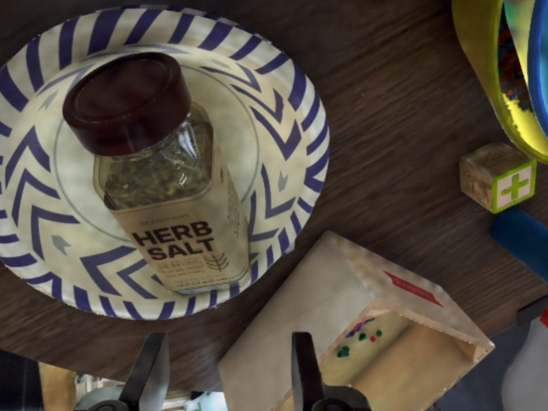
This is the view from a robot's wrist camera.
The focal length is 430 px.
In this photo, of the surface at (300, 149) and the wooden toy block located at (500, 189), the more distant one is the wooden toy block located at (500, 189).
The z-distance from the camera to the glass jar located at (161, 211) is 15.9 cm.
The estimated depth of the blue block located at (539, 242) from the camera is 29.4 cm.
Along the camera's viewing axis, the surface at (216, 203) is 16.5 cm out.
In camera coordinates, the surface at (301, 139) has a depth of 19.4 cm.
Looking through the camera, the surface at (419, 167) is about 27.3 cm away.
